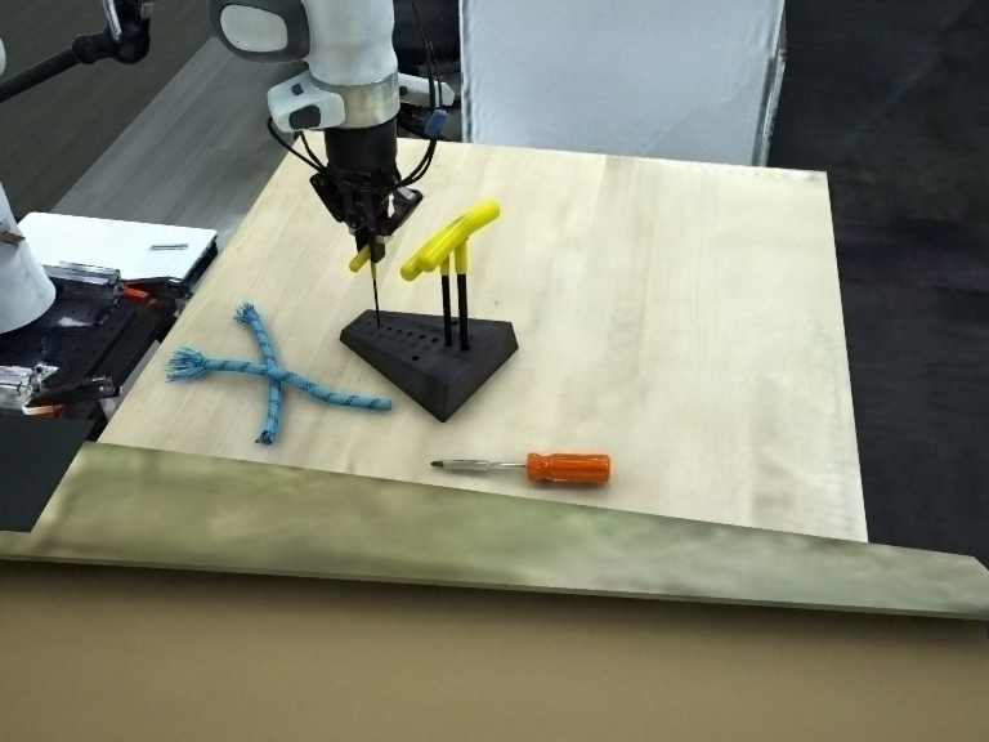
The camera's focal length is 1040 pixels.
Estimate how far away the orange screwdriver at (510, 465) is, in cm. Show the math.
True span ≈ 19.1 cm
Edge pixels: (431, 464), (611, 468)
Span in the image = sqrt((611 - 431)^2 + (468 - 464)^2) = 180 px
Distance from the camera = focal length * true span / span in the image = 1040 * 19.1 / 180 = 110.4 cm
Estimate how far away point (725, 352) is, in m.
1.246
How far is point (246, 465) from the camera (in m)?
0.658
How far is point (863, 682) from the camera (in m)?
0.548
